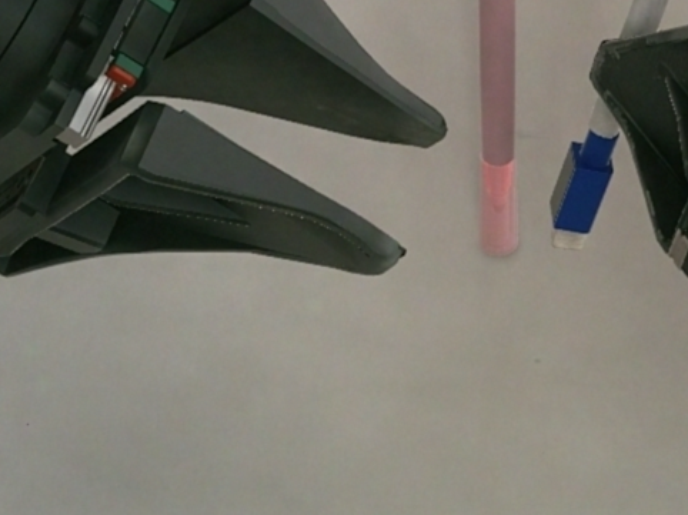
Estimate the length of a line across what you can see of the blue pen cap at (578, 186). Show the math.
Actual span ≈ 1.5 cm
Endpoints: (558, 179), (605, 196)
Span in the image = sqrt((605 - 558)^2 + (196 - 179)^2) = 50 px
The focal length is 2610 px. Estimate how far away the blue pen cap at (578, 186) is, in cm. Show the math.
Depth = focal length * actual span / span in the image = 2610 * 1.5 / 50 = 78.3 cm
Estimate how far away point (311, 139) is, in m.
0.948
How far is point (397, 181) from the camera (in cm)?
93.1
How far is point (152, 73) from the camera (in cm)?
66.6
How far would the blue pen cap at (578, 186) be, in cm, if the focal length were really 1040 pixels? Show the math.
Depth = focal length * actual span / span in the image = 1040 * 1.5 / 50 = 31.2 cm
